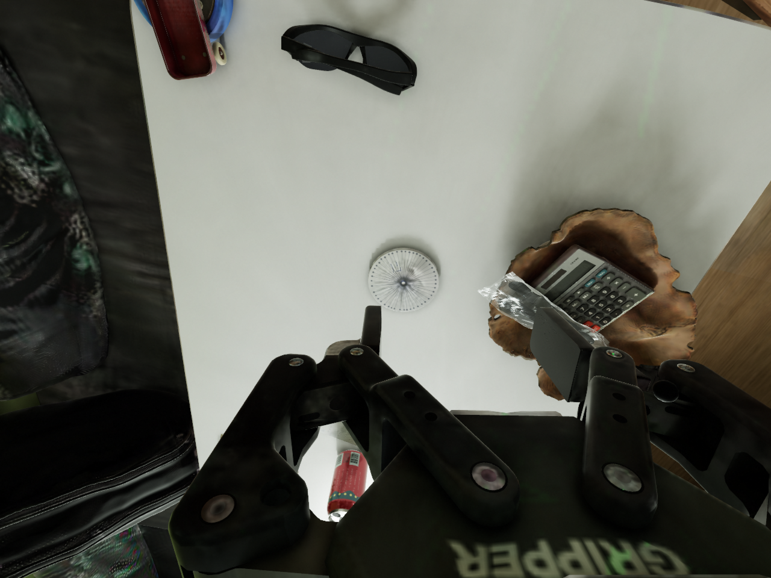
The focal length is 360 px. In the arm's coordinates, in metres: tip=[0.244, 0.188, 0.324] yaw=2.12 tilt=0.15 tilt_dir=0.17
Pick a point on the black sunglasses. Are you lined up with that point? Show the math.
Black sunglasses: pixel (393, 65)
Spot straight below the gripper: (427, 168)
Offset right in the picture ≈ -0.046 m
Offset up in the picture ≈ 0.109 m
Picture right, in the arm's axes = (cos(yaw), sin(yaw)) = (cos(2.12), sin(2.12)) = (-0.522, 0.853)
Picture up, in the arm's axes = (-sin(yaw), cos(yaw)) = (-0.853, -0.522)
Move = offset right × picture right + offset up × picture up = -0.046 × (-0.522, 0.853) + 0.109 × (-0.853, -0.522) = (-0.069, -0.096) m
Target = tip + move = (0.244, 0.188) + (-0.069, -0.096) = (0.175, 0.092) m
Distance to move = √((-0.069)² + (-0.096)²) = 0.118 m
Lined up (within 0.02 m)? 0.118 ≥ 0.02, so no
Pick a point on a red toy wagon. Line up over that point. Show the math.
Red toy wagon: pixel (199, 56)
Spot straight below the gripper: (427, 168)
Offset right in the picture ≈ -0.251 m
Offset up in the picture ≈ 0.113 m
Picture right, in the arm's axes = (cos(yaw), sin(yaw)) = (cos(2.12), sin(2.12)) = (-0.522, 0.853)
Picture up, in the arm's axes = (-sin(yaw), cos(yaw)) = (-0.853, -0.522)
Move = offset right × picture right + offset up × picture up = -0.251 × (-0.522, 0.853) + 0.113 × (-0.853, -0.522) = (0.035, -0.273) m
Target = tip + move = (0.244, 0.188) + (0.035, -0.273) = (0.279, -0.085) m
Distance to move = √(0.035² + (-0.273)²) = 0.275 m
Lined up before moving (within 0.02 m)? 0.275 ≥ 0.02, so no
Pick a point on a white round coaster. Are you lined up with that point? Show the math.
White round coaster: pixel (387, 276)
Spot straight below the gripper: (427, 168)
Offset right in the picture ≈ -0.047 m
Offset up in the picture ≈ -0.151 m
Picture right, in the arm's axes = (cos(yaw), sin(yaw)) = (cos(2.12), sin(2.12)) = (-0.522, 0.853)
Picture up, in the arm's axes = (-sin(yaw), cos(yaw)) = (-0.853, -0.522)
Move = offset right × picture right + offset up × picture up = -0.047 × (-0.522, 0.853) + (-0.151) × (-0.853, -0.522) = (0.153, 0.039) m
Target = tip + move = (0.244, 0.188) + (0.153, 0.039) = (0.397, 0.227) m
Distance to move = √(0.153² + 0.039²) = 0.158 m
Lined up (within 0.02 m)? 0.158 ≥ 0.02, so no
